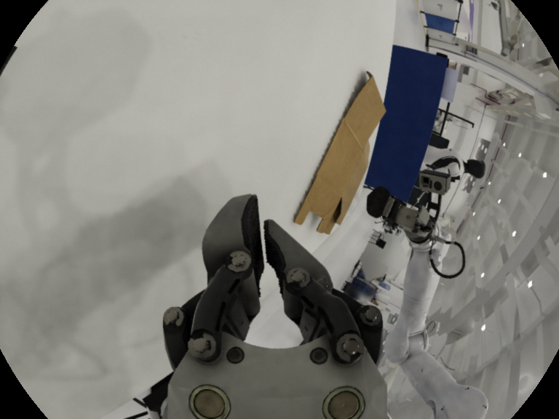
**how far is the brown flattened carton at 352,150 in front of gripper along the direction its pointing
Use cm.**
Around 16.8 centimeters

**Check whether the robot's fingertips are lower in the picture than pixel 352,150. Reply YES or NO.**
YES

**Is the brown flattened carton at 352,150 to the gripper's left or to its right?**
Right

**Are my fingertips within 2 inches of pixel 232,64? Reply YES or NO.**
NO

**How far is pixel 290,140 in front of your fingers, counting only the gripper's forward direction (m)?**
Around 0.080 meters

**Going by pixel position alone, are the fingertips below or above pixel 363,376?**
Above

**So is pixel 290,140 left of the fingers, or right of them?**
Right

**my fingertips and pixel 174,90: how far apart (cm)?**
Around 8.8 centimeters

